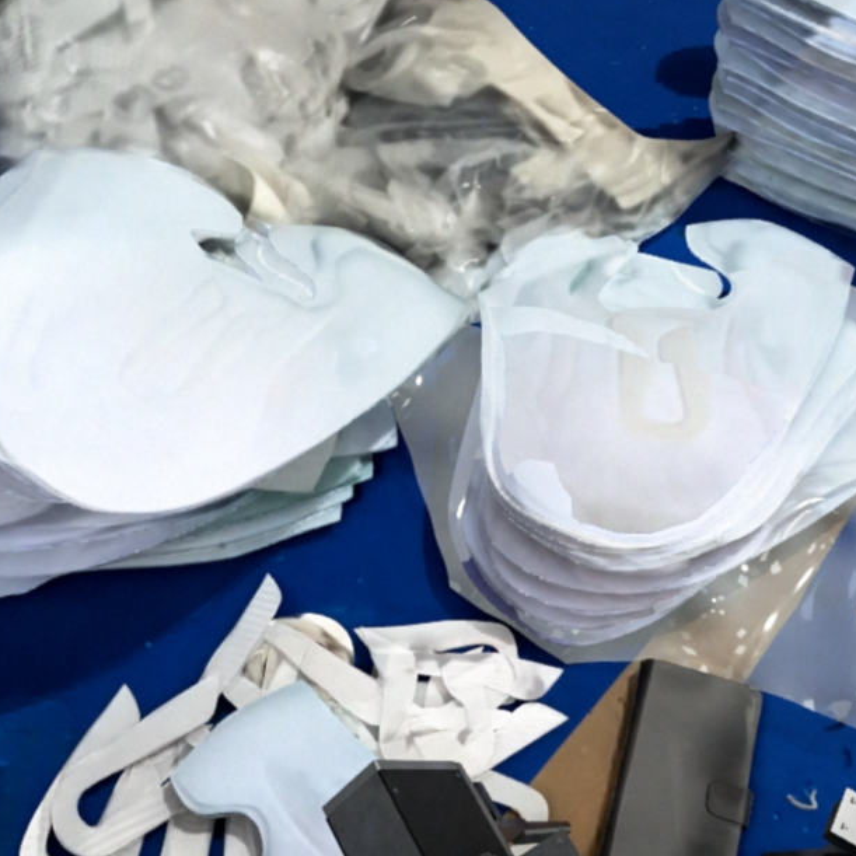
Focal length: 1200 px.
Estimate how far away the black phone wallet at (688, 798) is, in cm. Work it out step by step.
Physical span: about 8.7 cm
Edge pixels: (615, 782), (750, 812)
Apparent span = sqrt((750 - 615)^2 + (812 - 782)^2) = 138 px
Depth = focal length * physical span / apparent span = 1200 * 8.7 / 138 = 75.7 cm
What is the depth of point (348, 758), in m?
0.763
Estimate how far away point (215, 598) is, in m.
0.854
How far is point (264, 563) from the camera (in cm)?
87.1
